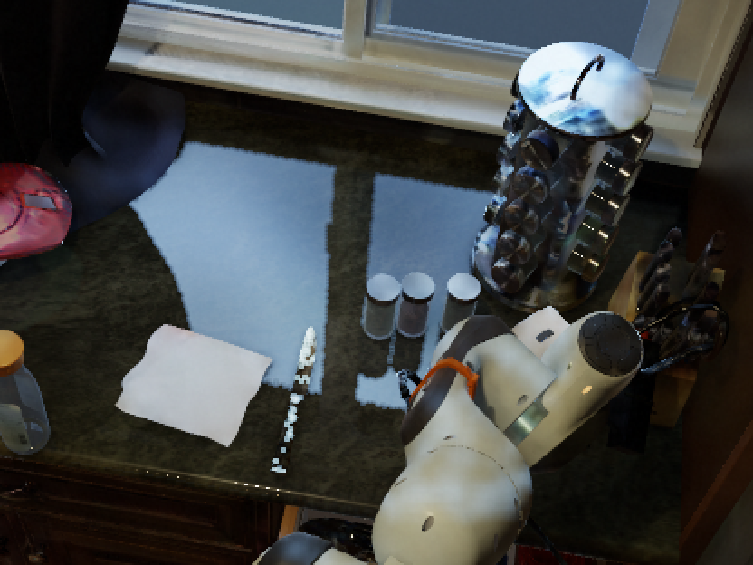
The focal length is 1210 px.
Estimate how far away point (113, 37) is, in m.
1.65
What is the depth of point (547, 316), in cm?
136.8
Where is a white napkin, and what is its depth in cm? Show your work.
Position in the image: (205, 397)
Edge pixels: (137, 364), (248, 401)
Apparent span = sqrt((248 - 137)^2 + (401 - 364)^2) = 117 px
Actual span ≈ 15.4 cm
Distance = focal length * actual span / apparent span = 1210 * 15.4 / 117 = 159.3 cm
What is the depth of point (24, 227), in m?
1.58
